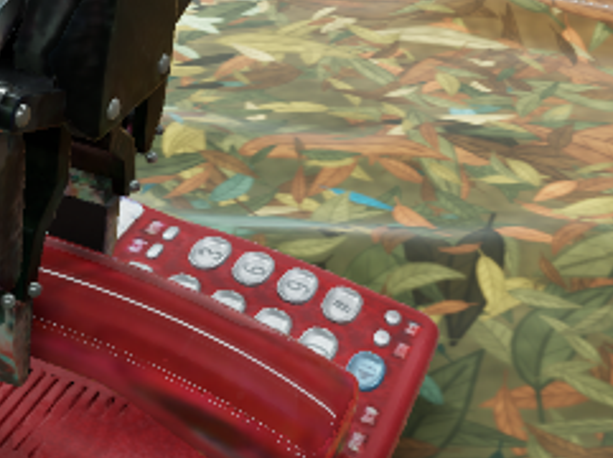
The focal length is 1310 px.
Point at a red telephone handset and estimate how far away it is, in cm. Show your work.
Location: (207, 398)
Opposite edges: (155, 420), (216, 298)
Apparent size = √((216 - 155)² + (420 - 298)²) = 136 px
Actual size ≈ 4.1 cm
Distance from the camera = focal length × actual size / apparent size = 1310 × 4.1 / 136 = 39.5 cm
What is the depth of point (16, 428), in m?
0.41
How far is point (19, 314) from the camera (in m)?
0.36
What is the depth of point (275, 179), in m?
0.67
